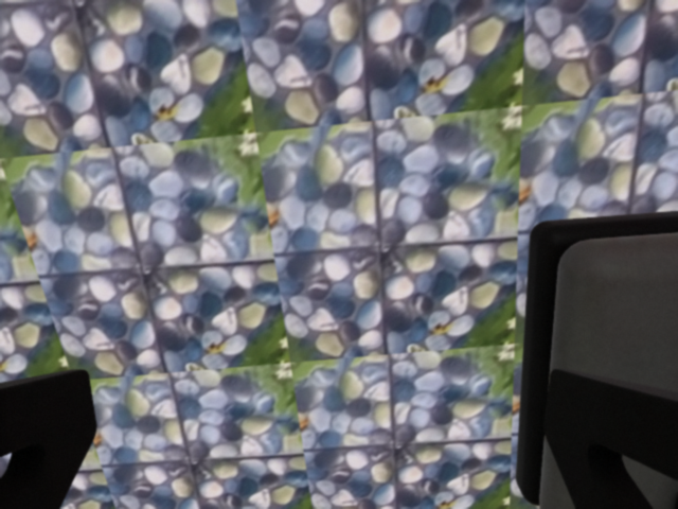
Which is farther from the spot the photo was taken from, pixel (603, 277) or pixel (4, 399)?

pixel (603, 277)

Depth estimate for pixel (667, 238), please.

about 533 mm

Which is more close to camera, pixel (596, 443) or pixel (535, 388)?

pixel (596, 443)

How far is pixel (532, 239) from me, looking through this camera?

about 623 mm

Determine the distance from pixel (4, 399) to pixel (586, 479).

about 91 mm

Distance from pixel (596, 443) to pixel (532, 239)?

about 602 mm

